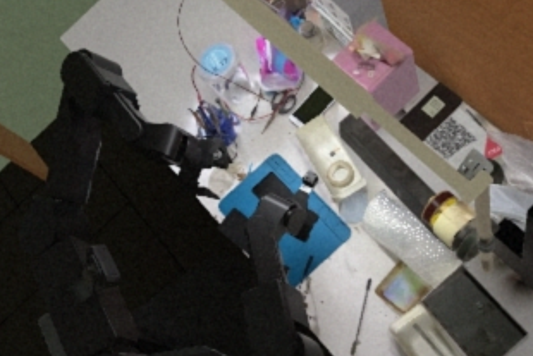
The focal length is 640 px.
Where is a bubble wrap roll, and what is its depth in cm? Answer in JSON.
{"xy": [432, 255], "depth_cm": 133.7}
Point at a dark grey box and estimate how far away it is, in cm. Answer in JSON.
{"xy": [470, 298], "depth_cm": 128.4}
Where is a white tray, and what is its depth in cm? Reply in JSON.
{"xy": [312, 140], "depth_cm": 157.7}
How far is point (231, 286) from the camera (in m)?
2.085
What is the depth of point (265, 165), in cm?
159.7
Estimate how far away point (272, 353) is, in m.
1.081
